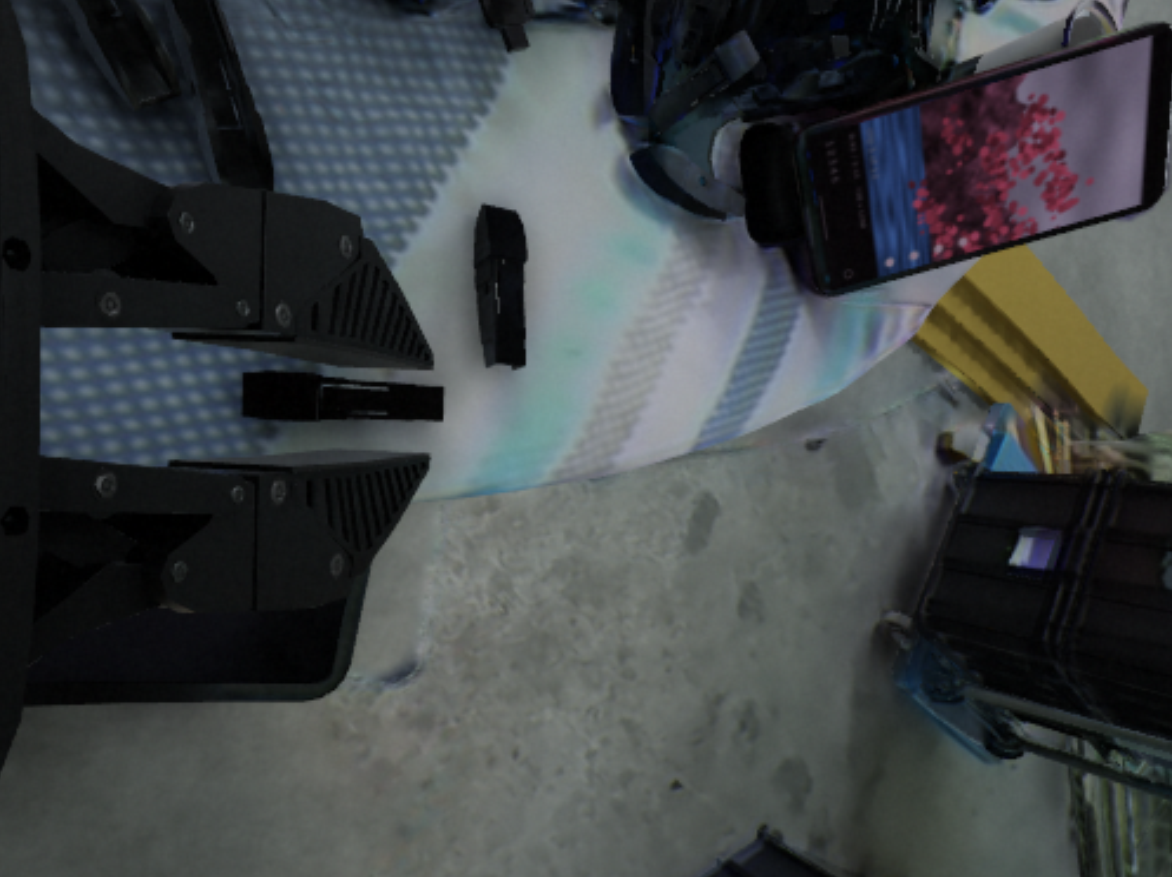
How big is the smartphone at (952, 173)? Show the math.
Physical size ≈ 15.7 cm
Edges: (801, 219), (1171, 108)
Apparent size = √((1171 − 801)² + (219 − 108)²) = 386 px
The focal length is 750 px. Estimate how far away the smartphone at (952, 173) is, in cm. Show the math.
Depth = focal length × physical size ÷ apparent size = 750 × 15.7 ÷ 386 = 30.5 cm
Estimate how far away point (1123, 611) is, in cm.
134.3
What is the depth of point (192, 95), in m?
0.194
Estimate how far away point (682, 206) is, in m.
0.300
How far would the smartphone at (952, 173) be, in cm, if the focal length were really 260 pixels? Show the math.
Depth = focal length × physical size ÷ apparent size = 260 × 15.7 ÷ 386 = 10.6 cm
